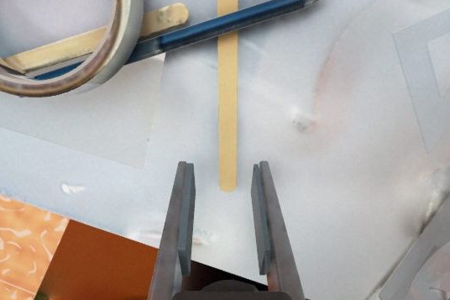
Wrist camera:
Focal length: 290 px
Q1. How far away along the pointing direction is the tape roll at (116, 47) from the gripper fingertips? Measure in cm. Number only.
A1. 1.8

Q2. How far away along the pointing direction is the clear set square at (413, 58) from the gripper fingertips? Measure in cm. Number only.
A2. 3.9

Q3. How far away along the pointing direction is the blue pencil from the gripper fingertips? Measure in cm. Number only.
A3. 3.8

